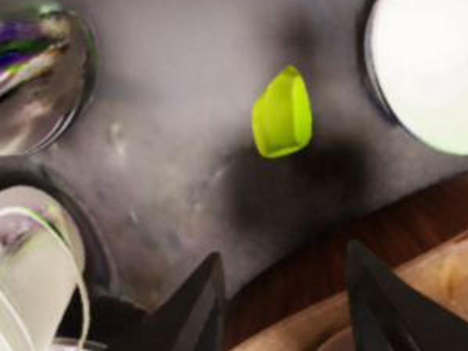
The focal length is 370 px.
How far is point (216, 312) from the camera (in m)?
0.104
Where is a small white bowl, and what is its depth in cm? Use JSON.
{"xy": [442, 22], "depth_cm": 20.8}
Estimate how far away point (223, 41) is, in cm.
21.6
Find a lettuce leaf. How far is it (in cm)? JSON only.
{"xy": [288, 121], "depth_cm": 22.9}
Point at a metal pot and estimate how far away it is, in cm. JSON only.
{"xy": [41, 72], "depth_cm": 14.9}
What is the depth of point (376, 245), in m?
0.213
